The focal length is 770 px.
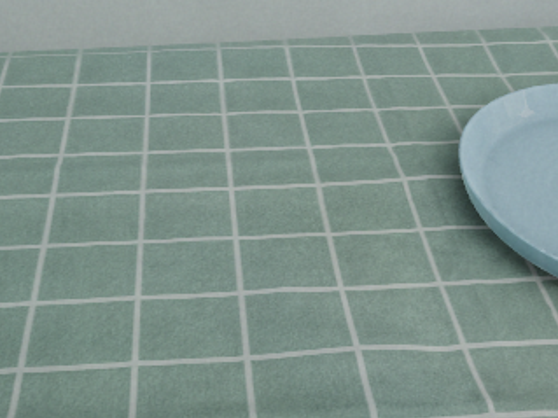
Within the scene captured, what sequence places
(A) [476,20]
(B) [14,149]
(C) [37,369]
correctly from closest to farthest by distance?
(C) [37,369], (B) [14,149], (A) [476,20]

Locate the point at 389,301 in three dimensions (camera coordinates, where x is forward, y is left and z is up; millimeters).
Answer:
(351, -50, -42)

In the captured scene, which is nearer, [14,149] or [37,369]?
[37,369]

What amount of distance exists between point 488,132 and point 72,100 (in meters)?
0.252

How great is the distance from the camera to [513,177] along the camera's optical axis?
1.381 feet

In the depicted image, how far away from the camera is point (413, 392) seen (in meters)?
0.309

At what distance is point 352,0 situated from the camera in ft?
1.782

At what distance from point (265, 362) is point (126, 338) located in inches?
2.40

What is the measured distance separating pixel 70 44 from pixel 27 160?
135 millimetres

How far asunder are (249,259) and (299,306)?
1.56 inches

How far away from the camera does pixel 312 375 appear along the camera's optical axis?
1.033ft

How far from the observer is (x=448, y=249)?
380 millimetres

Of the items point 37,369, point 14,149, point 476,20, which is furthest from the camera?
point 476,20

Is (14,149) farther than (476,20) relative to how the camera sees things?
No

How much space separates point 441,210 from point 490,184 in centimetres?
3.4

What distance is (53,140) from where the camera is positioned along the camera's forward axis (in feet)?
1.461

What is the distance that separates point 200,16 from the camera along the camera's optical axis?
1.754 ft

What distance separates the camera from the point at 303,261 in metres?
0.371

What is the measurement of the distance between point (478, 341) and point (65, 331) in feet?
0.588

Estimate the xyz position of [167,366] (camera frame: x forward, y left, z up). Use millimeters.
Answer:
(318, 47, -66)

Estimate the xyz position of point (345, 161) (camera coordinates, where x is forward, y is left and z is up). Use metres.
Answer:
(0.435, -0.037, 0.026)

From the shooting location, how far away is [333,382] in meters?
0.312
